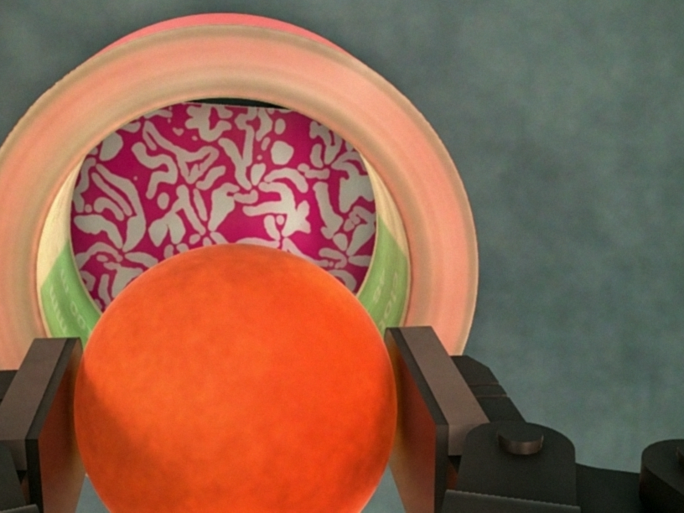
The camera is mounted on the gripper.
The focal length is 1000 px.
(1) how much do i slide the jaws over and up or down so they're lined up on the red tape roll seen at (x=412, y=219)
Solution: 35 millimeters right, 17 millimeters up
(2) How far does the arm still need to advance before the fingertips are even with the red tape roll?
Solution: 45 millimeters
